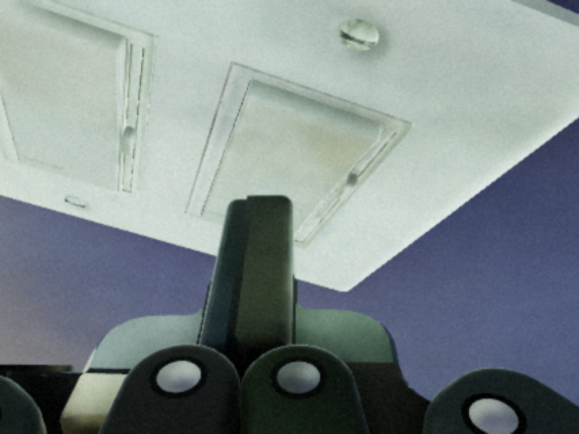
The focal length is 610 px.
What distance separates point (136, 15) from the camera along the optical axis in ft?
0.319

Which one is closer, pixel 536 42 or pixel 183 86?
pixel 536 42

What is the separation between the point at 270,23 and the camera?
93mm

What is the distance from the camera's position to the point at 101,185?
154 millimetres

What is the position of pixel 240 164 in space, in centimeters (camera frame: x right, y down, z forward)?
(-1.0, -1.1, 13.1)

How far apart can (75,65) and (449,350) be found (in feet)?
0.611

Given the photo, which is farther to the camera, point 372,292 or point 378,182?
point 372,292

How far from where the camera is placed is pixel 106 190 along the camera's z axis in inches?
6.21

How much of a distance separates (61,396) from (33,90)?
71mm

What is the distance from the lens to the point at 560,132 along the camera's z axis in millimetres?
109

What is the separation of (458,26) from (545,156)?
4.2 cm

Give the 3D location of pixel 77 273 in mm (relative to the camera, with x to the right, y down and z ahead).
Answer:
(-91, 24, 264)

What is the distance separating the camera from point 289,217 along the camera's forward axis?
0.094 metres

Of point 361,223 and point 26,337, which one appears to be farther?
point 26,337

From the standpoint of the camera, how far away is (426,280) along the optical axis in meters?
0.184

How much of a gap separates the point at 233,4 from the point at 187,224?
0.286 ft

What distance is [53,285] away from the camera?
0.960ft
